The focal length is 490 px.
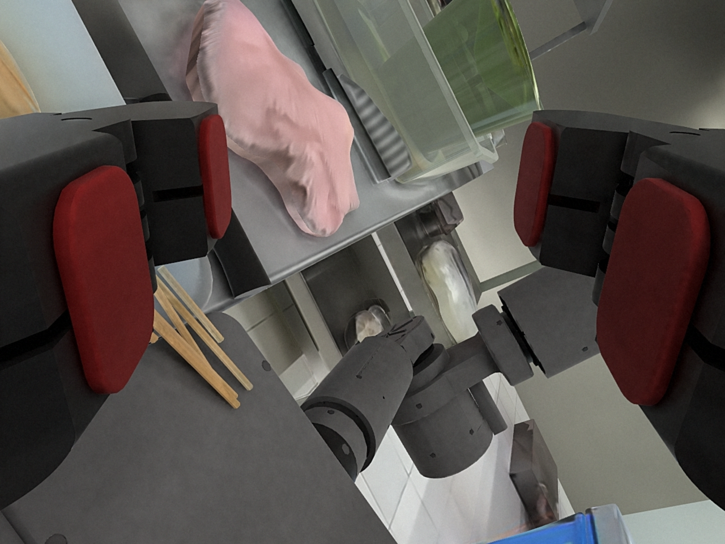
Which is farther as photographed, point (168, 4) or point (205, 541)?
point (168, 4)

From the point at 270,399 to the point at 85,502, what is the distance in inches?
3.35

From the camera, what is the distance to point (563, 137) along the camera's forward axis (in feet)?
0.41

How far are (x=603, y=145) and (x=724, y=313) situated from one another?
2.79 inches

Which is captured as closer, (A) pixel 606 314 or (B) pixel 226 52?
(A) pixel 606 314

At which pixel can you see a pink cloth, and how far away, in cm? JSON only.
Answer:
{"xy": [258, 119], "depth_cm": 30.8}

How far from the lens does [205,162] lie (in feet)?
0.43

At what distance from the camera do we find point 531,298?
1.121 ft

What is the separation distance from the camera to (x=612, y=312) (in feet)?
0.29

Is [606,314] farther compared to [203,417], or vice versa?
[203,417]

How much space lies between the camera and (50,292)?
2.53 inches

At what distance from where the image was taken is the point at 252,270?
0.26 meters

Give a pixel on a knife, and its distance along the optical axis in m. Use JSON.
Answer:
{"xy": [383, 174], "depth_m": 0.541}

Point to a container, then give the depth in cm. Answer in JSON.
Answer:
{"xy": [500, 13], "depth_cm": 55.6}

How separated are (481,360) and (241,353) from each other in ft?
0.65

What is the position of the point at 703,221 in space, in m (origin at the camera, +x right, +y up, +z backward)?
(0.045, 0.007, -0.066)

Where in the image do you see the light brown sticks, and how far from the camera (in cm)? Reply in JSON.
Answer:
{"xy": [199, 358], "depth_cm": 18.0}

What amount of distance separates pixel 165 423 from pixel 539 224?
0.13m

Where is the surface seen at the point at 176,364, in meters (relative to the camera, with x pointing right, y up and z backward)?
(-0.068, -0.034, -0.182)

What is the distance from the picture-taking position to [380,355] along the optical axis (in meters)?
0.31

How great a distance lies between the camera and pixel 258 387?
8.20 inches
